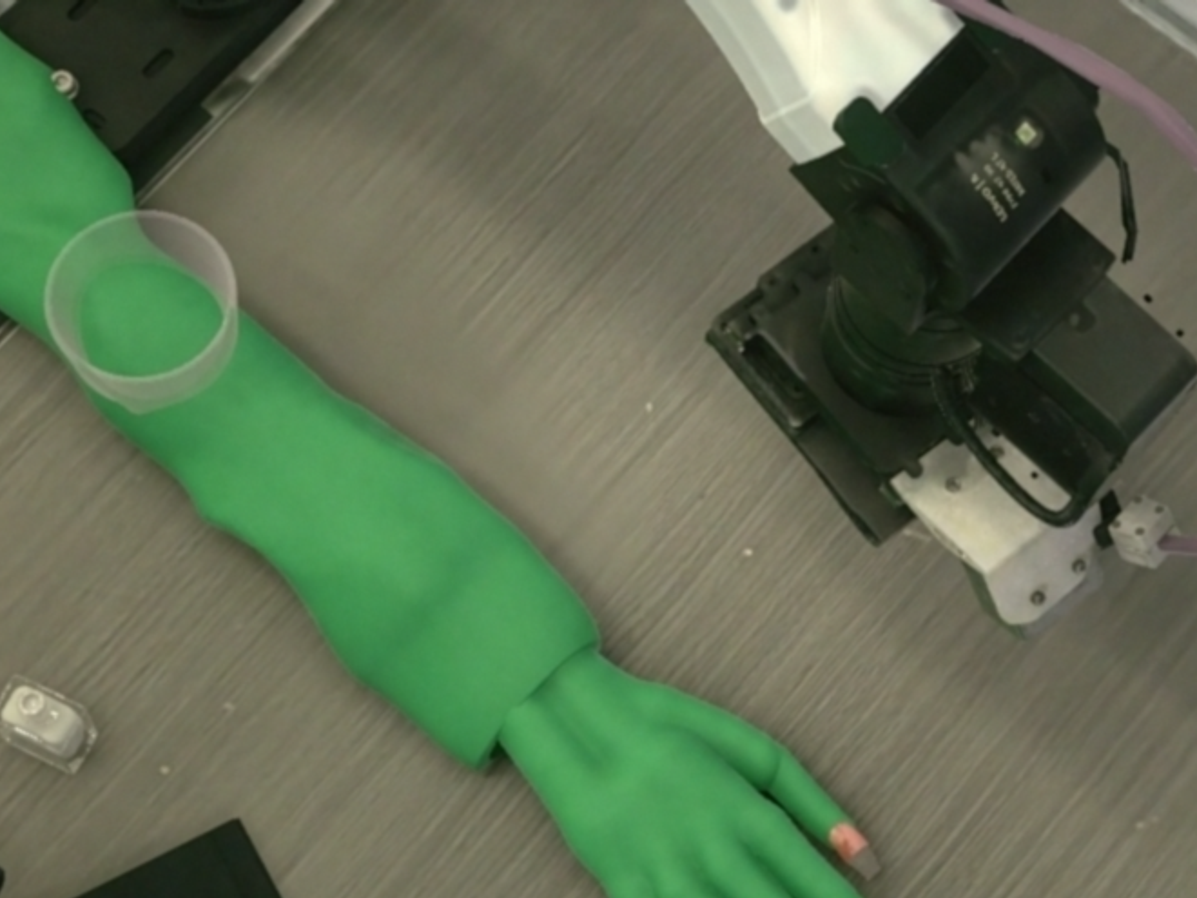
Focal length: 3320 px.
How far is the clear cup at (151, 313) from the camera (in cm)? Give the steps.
True size ~ 7.5 cm
Edges: (92, 225), (202, 390)
Size in pixels = sqrt((202 - 92)**2 + (390 - 225)**2) = 198 px
Depth = focal length * true size / size in pixels = 3320 * 7.5 / 198 = 125.8 cm
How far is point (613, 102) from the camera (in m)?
1.381
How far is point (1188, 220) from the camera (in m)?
1.374
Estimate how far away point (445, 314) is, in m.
1.344
